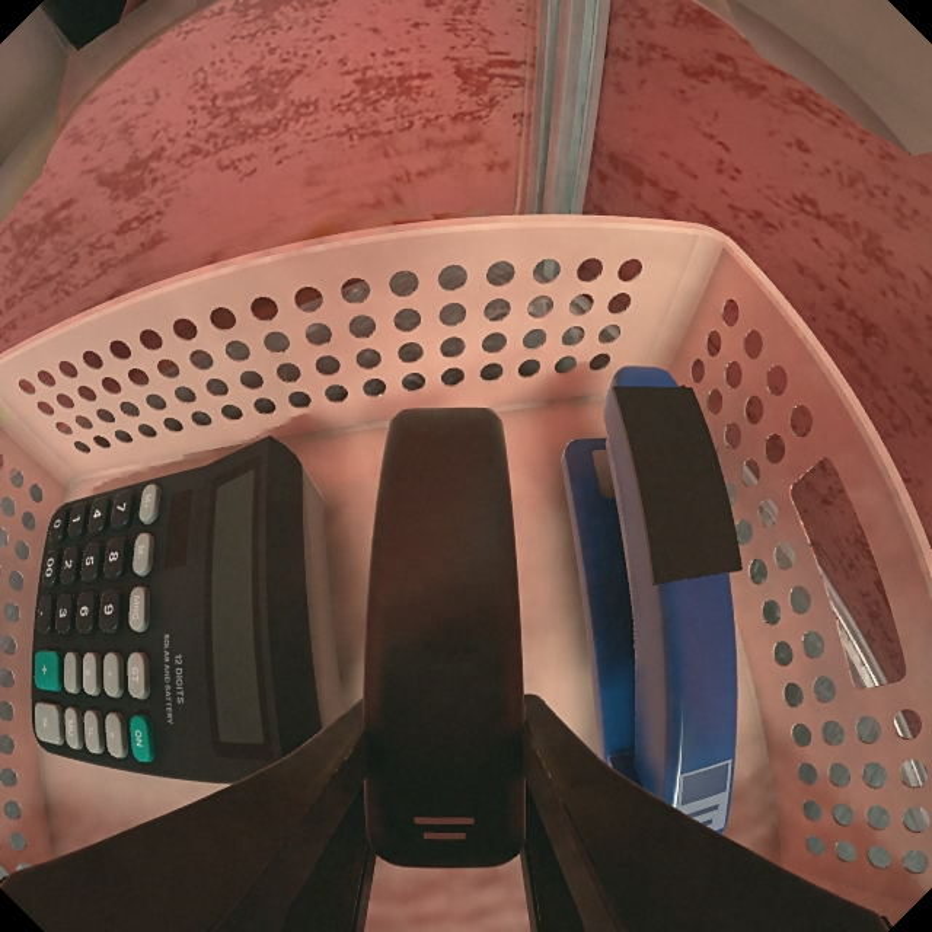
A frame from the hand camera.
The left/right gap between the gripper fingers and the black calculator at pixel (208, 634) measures 7.6 cm left.
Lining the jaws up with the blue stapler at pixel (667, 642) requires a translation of 5.3 cm right and 0.9 cm up.
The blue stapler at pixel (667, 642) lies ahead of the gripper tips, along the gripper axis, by 1.4 cm.
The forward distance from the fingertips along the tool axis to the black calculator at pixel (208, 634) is 3.2 cm.
